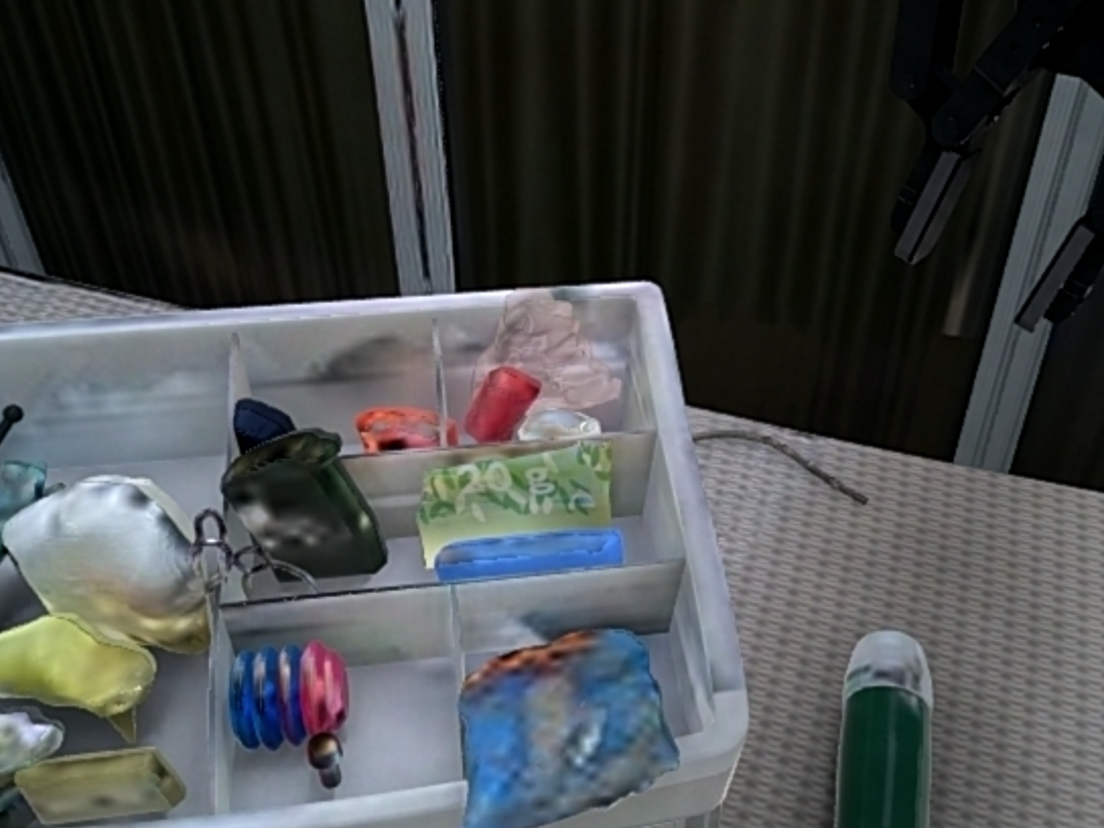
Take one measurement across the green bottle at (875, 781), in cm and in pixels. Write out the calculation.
Physical size ~ 3.8 cm
Edges: (836, 780), (931, 784)
Size in pixels = sqrt((931 - 836)**2 + (784 - 780)**2) = 95 px
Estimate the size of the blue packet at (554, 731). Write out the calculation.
Physical size ~ 4.7 cm
Edges: (464, 757), (661, 701)
Size in pixels = sqrt((661 - 464)**2 + (757 - 701)**2) = 205 px
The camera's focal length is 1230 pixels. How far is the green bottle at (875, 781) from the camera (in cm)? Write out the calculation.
Depth = focal length * physical size / size in pixels = 1230 * 3.8 / 95 = 49.2 cm
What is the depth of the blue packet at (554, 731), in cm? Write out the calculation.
Depth = focal length * physical size / size in pixels = 1230 * 4.7 / 205 = 28.2 cm
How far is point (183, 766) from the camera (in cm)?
30.1
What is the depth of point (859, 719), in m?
0.52
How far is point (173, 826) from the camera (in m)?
0.27
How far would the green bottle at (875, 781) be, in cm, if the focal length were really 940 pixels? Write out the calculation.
Depth = focal length * physical size / size in pixels = 940 * 3.8 / 95 = 37.6 cm
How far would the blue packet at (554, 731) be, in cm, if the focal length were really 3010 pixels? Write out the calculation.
Depth = focal length * physical size / size in pixels = 3010 * 4.7 / 205 = 69.0 cm
